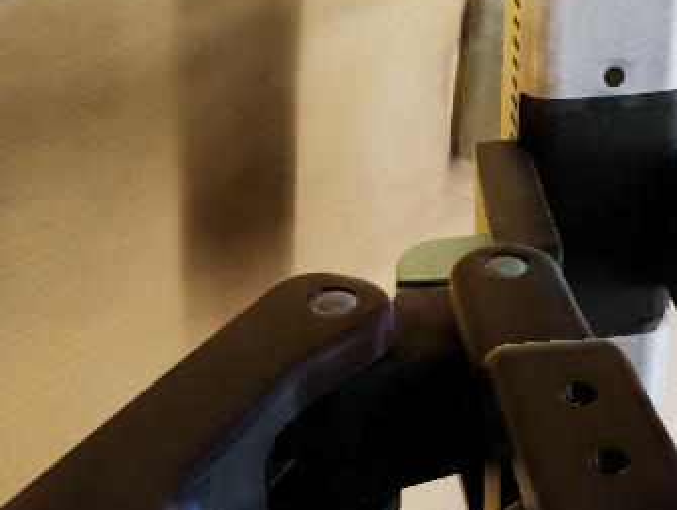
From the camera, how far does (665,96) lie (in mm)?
147

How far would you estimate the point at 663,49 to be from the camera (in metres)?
0.145

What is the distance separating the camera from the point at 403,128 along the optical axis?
24.1cm

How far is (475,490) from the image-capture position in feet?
0.400

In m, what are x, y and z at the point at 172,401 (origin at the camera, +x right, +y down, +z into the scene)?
(-0.014, 0.013, 0.100)

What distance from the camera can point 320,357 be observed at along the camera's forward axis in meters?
0.106

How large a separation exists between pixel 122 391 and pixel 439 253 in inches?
3.19

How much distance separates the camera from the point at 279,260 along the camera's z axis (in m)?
0.220

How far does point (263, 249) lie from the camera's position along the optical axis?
214 millimetres

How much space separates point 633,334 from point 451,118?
0.342 ft

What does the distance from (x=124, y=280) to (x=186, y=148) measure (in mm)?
23

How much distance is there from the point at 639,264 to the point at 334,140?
0.080m

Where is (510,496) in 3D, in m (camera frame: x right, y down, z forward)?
(0.015, 0.021, 0.098)

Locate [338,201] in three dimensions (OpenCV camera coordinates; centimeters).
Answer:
(0.0, -1.1, 23.0)

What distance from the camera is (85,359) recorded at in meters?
0.184

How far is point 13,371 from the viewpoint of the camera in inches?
6.78

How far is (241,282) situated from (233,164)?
0.025 meters
